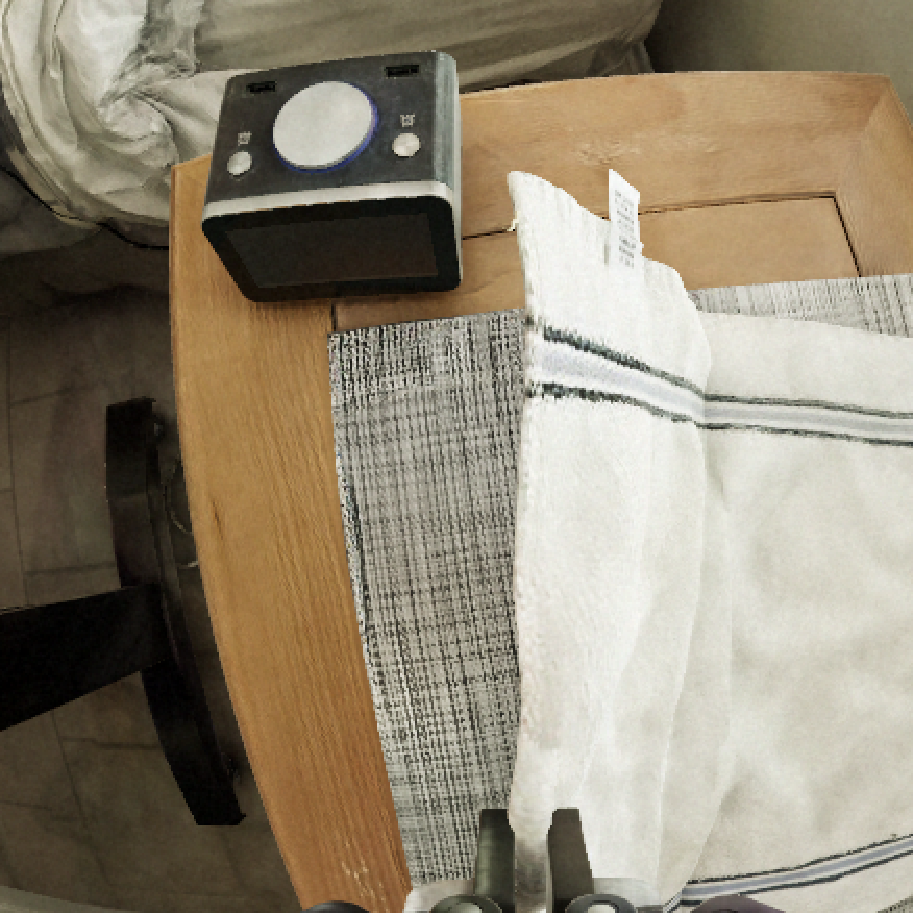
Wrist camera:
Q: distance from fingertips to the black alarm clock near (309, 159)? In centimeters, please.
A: about 22.3 cm
